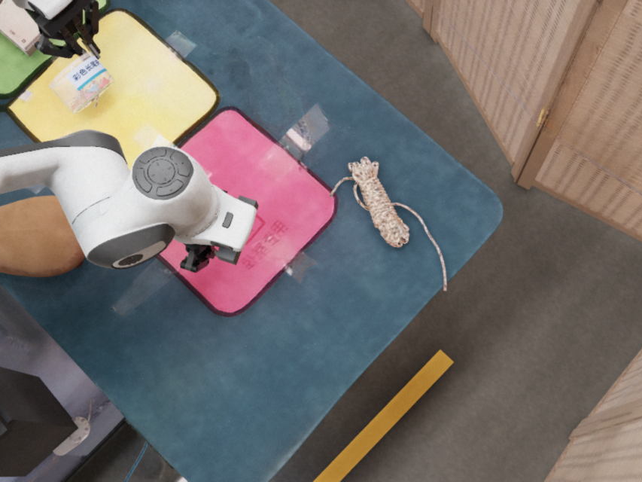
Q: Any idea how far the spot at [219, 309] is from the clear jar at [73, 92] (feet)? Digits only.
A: 1.4
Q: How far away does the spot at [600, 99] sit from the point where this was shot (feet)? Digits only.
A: 5.5
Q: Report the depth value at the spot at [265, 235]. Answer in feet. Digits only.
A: 4.9
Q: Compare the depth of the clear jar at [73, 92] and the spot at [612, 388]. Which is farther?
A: spot at [612, 388]
